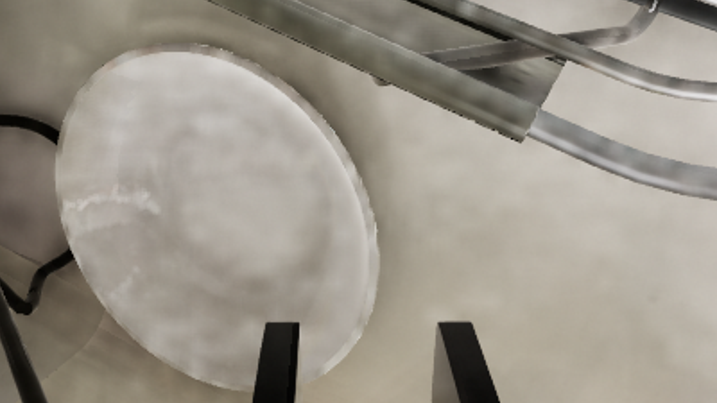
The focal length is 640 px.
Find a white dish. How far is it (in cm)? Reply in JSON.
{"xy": [239, 217], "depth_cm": 26.1}
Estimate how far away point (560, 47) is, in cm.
11.5
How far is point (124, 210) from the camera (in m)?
0.270
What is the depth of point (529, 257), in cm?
22.1
